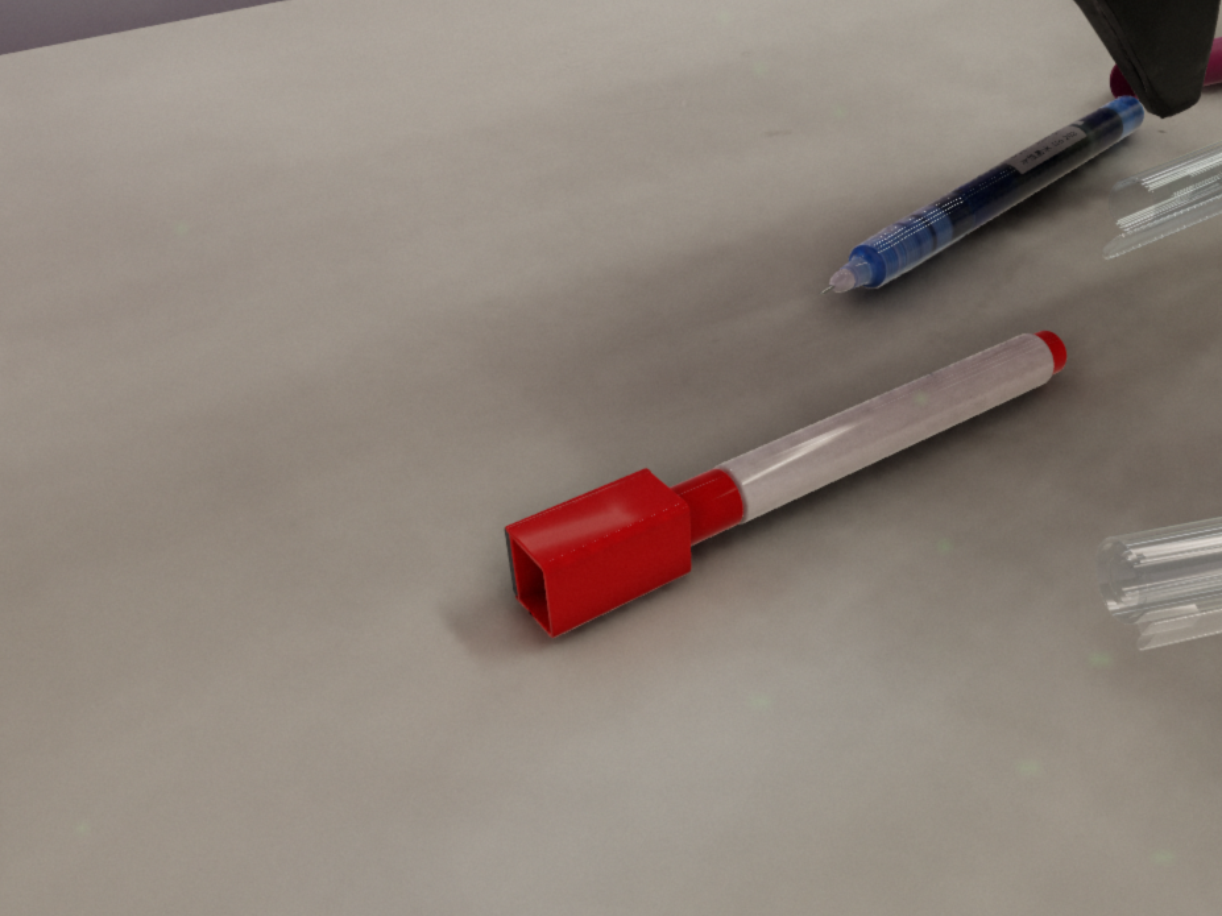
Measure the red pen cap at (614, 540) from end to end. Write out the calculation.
Actual size ≈ 3.6 cm
Edges: (513, 590), (735, 483)
Size in the image = √((735 - 513)² + (590 - 483)²) = 246 px
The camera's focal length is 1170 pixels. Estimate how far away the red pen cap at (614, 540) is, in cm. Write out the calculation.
Depth = focal length · actual size / size in the image = 1170 · 3.6 / 246 = 17.1 cm
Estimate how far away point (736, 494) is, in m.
0.171
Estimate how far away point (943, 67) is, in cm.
35.0
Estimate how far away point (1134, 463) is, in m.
0.188
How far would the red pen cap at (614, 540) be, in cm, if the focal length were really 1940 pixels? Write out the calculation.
Depth = focal length · actual size / size in the image = 1940 · 3.6 / 246 = 28.4 cm
